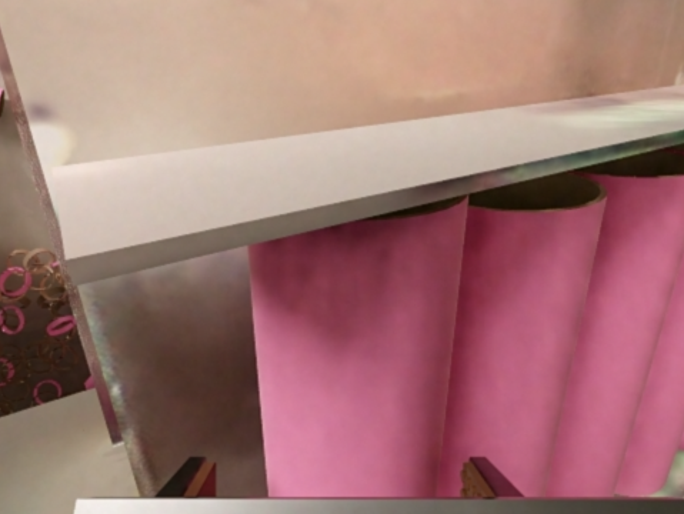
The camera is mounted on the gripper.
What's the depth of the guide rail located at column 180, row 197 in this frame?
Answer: 7.6 cm.
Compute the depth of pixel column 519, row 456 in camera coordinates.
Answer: About 15.0 cm.
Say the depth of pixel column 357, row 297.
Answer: 9.5 cm from the camera.
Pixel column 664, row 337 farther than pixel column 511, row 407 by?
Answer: I'd say 5.8 cm.
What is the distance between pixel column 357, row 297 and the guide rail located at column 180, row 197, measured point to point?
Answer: Around 3.9 cm, point to point.
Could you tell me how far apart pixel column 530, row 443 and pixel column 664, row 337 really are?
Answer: About 9.4 cm apart.
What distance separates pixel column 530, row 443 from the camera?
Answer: Pixel column 530, row 443 sits about 14.9 cm away.
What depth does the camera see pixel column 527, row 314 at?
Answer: Roughly 12.9 cm from the viewpoint.
